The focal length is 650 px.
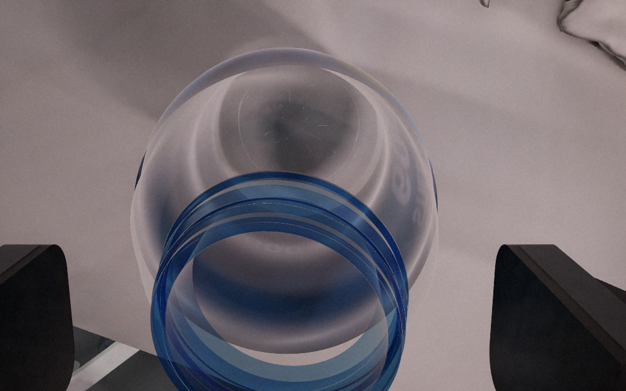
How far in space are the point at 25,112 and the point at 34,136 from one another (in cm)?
1.1

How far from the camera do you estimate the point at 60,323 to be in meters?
0.09

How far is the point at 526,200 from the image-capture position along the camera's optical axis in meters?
0.30

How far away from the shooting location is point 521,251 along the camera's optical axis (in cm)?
8.5

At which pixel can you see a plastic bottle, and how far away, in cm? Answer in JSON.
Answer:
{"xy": [324, 224], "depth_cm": 8.4}

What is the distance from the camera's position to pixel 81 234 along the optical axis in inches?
11.97

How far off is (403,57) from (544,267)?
217 mm

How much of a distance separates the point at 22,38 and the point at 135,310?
13.4 centimetres

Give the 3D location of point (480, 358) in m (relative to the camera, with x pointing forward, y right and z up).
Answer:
(0.320, 0.083, -0.081)

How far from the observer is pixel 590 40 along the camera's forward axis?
0.27 meters

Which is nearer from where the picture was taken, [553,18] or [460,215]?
[553,18]

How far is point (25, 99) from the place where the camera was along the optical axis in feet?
0.95

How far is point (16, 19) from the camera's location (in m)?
0.28

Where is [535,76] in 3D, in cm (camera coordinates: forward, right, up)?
(28.6, 9.8, 5.3)

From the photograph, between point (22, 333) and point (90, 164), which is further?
point (90, 164)

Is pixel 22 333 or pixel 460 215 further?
pixel 460 215

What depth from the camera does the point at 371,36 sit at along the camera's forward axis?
28.2 centimetres

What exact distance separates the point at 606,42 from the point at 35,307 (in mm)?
255
